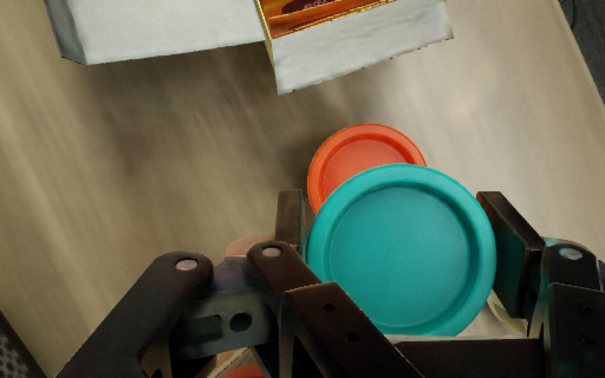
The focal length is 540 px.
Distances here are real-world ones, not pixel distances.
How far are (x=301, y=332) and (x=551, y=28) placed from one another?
253 mm

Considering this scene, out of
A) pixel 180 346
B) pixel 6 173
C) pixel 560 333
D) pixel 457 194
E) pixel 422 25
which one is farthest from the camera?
pixel 6 173

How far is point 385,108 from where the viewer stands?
283mm

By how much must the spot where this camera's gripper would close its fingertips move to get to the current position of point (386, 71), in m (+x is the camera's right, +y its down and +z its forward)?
(0.017, -0.069, 0.109)

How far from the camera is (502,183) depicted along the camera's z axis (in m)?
0.286

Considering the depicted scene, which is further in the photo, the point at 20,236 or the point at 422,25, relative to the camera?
the point at 20,236

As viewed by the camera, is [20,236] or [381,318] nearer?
[381,318]

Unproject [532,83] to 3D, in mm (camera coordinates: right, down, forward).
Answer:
(120, -55, 284)

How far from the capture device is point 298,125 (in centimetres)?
28.2

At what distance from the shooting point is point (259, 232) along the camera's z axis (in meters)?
0.284

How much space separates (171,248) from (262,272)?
17.9 cm

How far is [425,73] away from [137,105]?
15.0 cm

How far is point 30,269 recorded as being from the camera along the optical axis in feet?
0.925

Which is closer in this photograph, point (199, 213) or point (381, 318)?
point (381, 318)

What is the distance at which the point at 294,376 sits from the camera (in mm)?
103

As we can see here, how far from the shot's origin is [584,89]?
28.5 cm

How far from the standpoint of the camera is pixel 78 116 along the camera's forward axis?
0.917 feet

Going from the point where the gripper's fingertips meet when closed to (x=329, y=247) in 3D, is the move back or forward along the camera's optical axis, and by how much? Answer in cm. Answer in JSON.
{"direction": "back", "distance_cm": 2.3}

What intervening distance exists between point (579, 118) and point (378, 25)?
0.504 feet

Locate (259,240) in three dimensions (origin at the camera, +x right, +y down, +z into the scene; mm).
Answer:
(-11, 13, 139)

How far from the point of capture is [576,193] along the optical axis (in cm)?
28.7

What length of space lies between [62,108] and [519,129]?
0.237 meters

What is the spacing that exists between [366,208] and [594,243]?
0.643 feet

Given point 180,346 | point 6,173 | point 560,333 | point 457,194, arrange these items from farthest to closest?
point 6,173
point 457,194
point 180,346
point 560,333

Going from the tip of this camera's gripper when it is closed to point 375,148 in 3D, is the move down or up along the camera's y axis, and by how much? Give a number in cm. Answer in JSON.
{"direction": "up", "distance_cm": 2.6}

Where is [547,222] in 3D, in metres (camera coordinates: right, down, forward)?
(0.130, 0.018, 0.287)

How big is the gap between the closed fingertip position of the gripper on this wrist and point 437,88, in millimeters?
133
